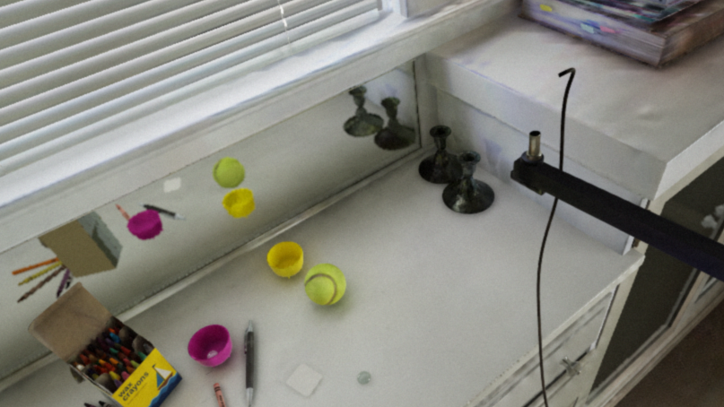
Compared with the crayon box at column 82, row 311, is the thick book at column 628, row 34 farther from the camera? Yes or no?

Yes.

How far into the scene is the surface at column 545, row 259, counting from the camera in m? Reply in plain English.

Maybe 0.746 m.

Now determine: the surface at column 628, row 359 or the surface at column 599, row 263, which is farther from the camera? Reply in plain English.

The surface at column 628, row 359 lies farther out.

